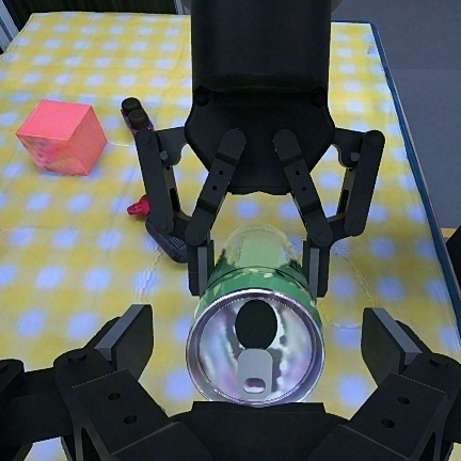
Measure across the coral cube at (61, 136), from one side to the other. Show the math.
Physical size ≈ 9.5 cm
Edges: (57, 171), (66, 101)
Size in the image = √((66 − 57)² + (171 − 101)²) = 71 px
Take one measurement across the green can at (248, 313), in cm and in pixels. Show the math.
Physical size ≈ 5.1 cm
Edges: (196, 306), (322, 323)
Size in the image = √((322 − 196)² + (323 − 306)²) = 127 px
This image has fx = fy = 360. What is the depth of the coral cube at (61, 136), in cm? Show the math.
Depth = focal length × physical size ÷ size in the image = 360 × 9.5 ÷ 71 = 48.2 cm
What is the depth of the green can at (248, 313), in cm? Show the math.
Depth = focal length × physical size ÷ size in the image = 360 × 5.1 ÷ 127 = 14.5 cm
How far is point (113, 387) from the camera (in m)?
0.079
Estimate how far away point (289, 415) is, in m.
0.080
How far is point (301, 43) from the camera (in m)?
0.167
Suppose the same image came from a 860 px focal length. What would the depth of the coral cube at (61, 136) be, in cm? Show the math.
Depth = focal length × physical size ÷ size in the image = 860 × 9.5 ÷ 71 = 115.1 cm
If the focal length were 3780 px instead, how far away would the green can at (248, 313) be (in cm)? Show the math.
Depth = focal length × physical size ÷ size in the image = 3780 × 5.1 ÷ 127 = 151.8 cm
